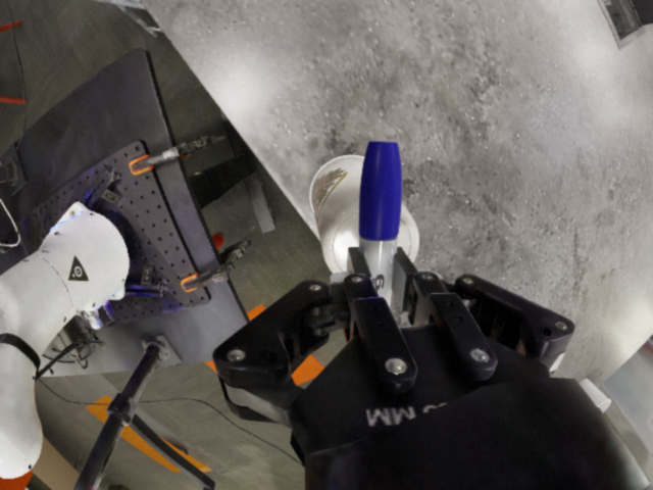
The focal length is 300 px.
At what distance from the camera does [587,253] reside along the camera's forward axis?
0.372 metres

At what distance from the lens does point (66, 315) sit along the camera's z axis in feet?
0.956

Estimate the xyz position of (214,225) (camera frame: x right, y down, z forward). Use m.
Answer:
(-0.524, -0.093, 1.360)

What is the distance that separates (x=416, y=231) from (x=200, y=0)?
0.333 meters

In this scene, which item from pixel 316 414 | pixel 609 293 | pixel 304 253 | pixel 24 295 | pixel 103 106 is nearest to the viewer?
pixel 316 414

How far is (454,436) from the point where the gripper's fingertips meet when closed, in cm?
14.1

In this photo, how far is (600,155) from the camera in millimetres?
310

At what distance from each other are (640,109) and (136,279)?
3.097 feet

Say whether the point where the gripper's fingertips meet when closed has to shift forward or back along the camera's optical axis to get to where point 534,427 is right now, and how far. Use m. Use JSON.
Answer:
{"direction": "back", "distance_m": 0.143}

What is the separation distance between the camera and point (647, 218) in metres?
0.350

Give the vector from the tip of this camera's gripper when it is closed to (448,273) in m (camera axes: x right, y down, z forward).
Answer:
(0.132, 0.027, 0.199)

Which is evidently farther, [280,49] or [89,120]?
[89,120]

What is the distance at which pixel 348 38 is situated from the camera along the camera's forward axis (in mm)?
267

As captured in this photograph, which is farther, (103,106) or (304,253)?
(304,253)

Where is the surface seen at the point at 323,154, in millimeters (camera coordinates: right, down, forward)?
(-3, -97, 316)

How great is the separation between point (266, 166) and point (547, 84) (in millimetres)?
370

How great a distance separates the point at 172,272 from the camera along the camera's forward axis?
484 mm

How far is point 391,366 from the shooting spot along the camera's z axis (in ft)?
0.242

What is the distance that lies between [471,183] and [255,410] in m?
0.338

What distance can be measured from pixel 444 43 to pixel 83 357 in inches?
37.76

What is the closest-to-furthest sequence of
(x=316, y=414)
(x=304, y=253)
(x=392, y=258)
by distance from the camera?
(x=316, y=414)
(x=392, y=258)
(x=304, y=253)

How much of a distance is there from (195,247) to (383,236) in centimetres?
41.1

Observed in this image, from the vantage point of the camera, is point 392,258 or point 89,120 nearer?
point 392,258

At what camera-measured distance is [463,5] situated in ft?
0.809

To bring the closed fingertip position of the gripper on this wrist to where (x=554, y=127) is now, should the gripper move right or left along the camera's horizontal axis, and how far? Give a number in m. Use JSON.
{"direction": "right", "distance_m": 0.271}

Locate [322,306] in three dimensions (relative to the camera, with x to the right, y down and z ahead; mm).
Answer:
(-1, 25, 121)

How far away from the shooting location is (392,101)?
11.59 inches
